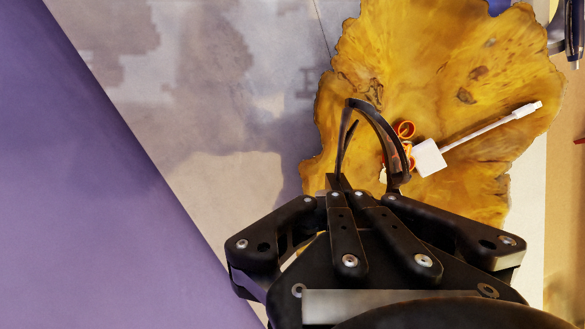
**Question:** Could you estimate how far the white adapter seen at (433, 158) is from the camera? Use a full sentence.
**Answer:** The image puts the white adapter seen at (433, 158) at a depth of 0.212 metres.

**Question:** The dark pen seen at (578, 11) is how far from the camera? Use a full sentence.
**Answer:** In this image, the depth of the dark pen seen at (578, 11) is roughly 0.168 metres.

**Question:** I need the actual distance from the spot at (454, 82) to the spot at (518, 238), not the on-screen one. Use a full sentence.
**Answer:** The segment joining the spot at (454, 82) and the spot at (518, 238) has a length of 0.161 metres.

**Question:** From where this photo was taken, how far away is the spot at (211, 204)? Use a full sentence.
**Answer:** The range from the camera to the spot at (211, 204) is 0.242 metres.

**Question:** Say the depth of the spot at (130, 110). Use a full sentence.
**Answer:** From the viewpoint of this photo, the spot at (130, 110) is 0.203 metres away.

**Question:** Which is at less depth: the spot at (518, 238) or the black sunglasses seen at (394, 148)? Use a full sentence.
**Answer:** Between the spot at (518, 238) and the black sunglasses seen at (394, 148), the lens is nearest to the spot at (518, 238).

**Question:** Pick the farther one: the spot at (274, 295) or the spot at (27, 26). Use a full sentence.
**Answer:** Measured from the camera, the farther of the spot at (274, 295) and the spot at (27, 26) is the spot at (27, 26).

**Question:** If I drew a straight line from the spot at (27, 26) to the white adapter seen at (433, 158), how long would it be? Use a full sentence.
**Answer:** Measured in 3D, the distance from the spot at (27, 26) to the white adapter seen at (433, 158) is 0.407 metres.

